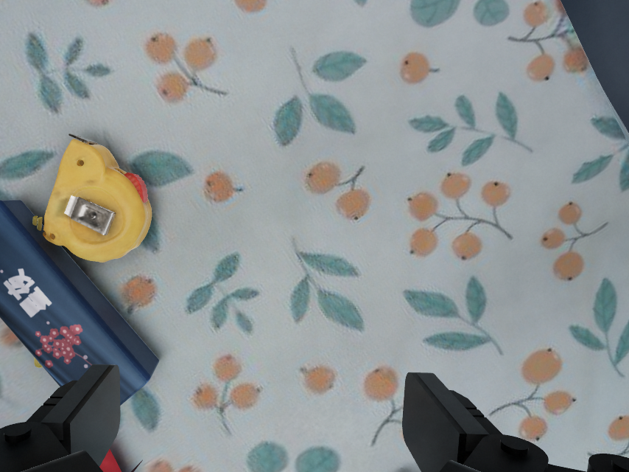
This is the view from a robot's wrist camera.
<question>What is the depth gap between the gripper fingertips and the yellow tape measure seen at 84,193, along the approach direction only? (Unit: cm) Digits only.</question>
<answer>17.8</answer>
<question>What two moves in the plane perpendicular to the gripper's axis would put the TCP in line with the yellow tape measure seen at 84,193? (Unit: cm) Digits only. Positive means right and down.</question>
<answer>(-11.8, -5.7)</answer>
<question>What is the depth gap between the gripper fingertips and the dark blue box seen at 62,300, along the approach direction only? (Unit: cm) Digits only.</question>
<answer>16.9</answer>
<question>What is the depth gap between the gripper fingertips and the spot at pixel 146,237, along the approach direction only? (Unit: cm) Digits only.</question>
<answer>21.1</answer>
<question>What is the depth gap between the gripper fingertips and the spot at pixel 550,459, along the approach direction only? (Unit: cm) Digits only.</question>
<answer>21.1</answer>
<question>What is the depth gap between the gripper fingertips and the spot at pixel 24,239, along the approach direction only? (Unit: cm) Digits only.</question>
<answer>17.1</answer>
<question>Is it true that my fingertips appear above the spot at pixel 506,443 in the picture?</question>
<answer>Yes</answer>
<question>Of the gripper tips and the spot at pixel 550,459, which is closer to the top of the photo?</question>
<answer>The gripper tips</answer>
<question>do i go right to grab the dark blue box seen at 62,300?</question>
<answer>No</answer>
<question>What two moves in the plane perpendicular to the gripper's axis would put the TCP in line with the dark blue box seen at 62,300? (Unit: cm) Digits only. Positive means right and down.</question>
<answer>(-13.3, 1.5)</answer>
